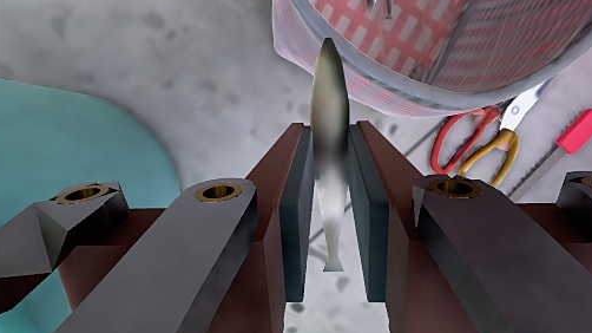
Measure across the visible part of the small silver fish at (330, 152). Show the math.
Actual span ≈ 7.9 cm
Endpoints: (330, 37), (330, 271)
Apparent span = 271 - 37 = 234 px
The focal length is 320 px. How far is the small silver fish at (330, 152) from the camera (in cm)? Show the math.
Depth = focal length * actual span / apparent span = 320 * 7.9 / 234 = 10.8 cm
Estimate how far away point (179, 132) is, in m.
0.38
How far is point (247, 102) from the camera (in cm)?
38.0
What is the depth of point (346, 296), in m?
0.44
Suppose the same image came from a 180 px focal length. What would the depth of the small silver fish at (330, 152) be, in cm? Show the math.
Depth = focal length * actual span / apparent span = 180 * 7.9 / 234 = 6.1 cm
